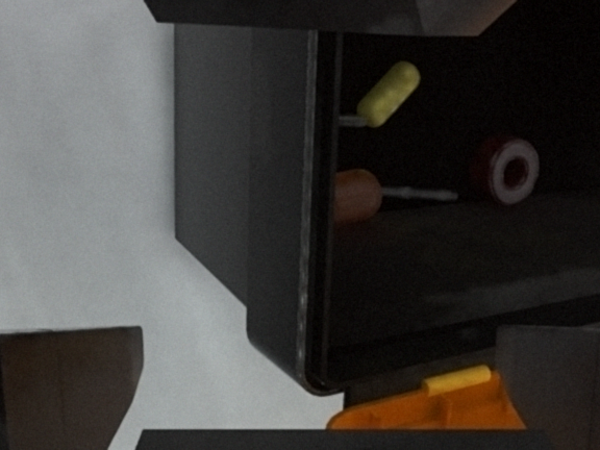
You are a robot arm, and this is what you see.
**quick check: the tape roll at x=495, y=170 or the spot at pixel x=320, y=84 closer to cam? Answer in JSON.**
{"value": "spot at pixel x=320, y=84"}

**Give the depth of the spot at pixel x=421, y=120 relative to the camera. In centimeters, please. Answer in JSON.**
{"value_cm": 43.2}

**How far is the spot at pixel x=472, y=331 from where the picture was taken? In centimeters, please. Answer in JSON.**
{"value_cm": 29.4}

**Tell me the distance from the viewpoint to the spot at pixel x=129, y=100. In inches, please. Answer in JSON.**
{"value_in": 13.8}

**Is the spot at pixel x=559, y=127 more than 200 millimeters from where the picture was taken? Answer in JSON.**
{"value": true}

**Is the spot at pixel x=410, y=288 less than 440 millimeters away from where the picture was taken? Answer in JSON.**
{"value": true}

